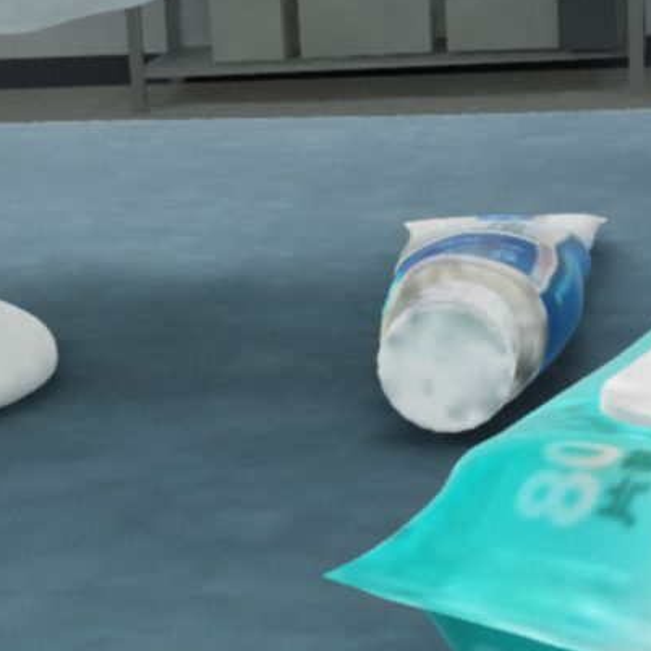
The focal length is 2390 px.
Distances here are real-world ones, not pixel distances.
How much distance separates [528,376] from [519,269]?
0.024 m

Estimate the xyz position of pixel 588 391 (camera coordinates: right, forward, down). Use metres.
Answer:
(0.043, 0.394, 0.011)

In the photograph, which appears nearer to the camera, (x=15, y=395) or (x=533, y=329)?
(x=533, y=329)

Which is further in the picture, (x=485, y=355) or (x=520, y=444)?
(x=485, y=355)

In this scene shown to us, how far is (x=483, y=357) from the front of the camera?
50.8 cm

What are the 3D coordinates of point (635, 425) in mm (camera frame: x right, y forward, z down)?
(48, 374, 16)

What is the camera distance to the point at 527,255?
56.0cm

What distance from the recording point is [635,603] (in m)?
0.349

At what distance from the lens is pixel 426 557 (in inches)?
14.25

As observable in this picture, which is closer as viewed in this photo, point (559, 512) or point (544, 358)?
point (559, 512)

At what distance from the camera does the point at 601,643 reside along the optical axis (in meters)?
0.342

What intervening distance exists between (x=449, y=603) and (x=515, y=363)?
0.170 metres

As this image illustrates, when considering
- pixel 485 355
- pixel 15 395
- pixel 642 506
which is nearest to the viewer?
pixel 642 506

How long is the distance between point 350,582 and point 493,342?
0.157 m

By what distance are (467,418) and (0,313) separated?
144mm

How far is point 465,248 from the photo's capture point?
0.565 metres

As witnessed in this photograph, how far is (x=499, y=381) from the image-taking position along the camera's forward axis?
509 millimetres

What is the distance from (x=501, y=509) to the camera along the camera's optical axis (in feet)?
1.190

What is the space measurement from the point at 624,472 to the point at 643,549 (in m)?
0.013

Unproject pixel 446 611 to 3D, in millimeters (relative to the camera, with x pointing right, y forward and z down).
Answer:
(18, 349, 42)

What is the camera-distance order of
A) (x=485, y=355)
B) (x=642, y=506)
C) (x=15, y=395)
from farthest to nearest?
(x=15, y=395) → (x=485, y=355) → (x=642, y=506)

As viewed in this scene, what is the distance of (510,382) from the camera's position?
0.509m

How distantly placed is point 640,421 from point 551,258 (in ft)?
0.653
